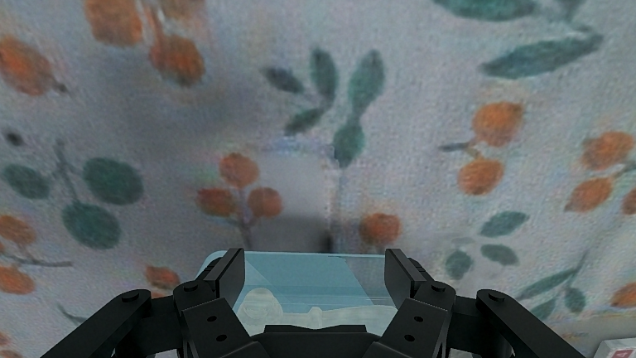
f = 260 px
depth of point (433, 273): 7 inches
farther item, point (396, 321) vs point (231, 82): Point (231, 82)
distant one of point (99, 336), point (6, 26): Point (6, 26)
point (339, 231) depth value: 6 inches
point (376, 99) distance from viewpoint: 5 inches
